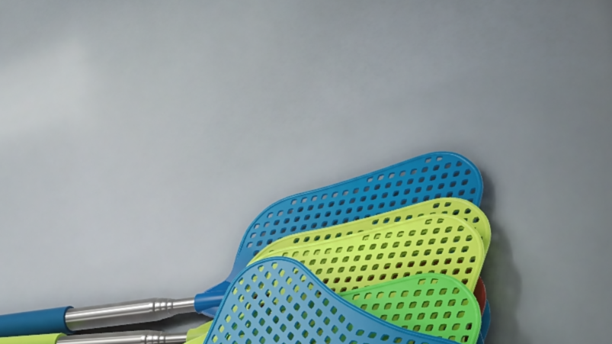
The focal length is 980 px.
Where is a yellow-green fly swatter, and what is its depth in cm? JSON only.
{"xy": [405, 226], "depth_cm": 36.2}
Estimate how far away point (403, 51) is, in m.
0.420
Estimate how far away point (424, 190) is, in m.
0.377
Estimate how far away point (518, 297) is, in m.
0.348
